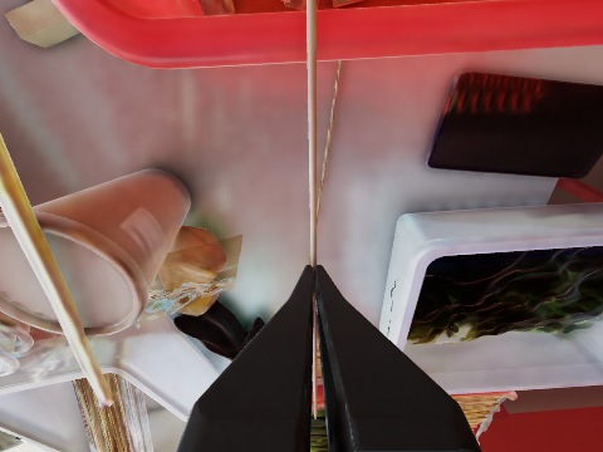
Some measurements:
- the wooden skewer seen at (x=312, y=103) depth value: 7 cm
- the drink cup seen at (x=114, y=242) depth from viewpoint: 13 cm
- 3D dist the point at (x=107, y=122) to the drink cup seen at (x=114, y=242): 15 cm
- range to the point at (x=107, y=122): 21 cm
